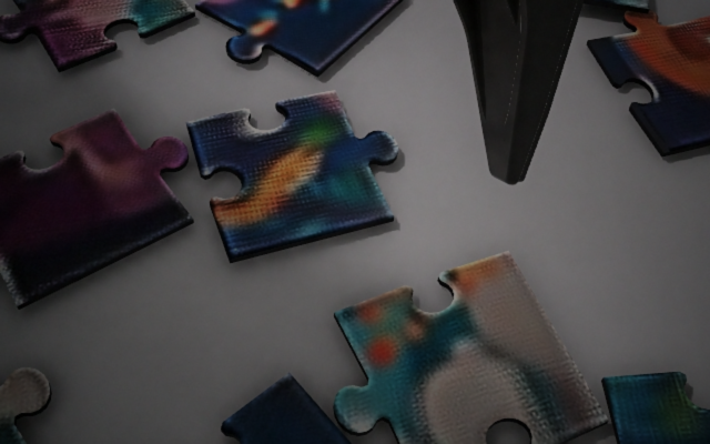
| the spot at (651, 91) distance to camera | 9.6 inches |
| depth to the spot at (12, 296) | 7.6 inches |
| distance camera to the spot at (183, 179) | 8.6 inches |
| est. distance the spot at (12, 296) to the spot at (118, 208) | 1.3 inches |
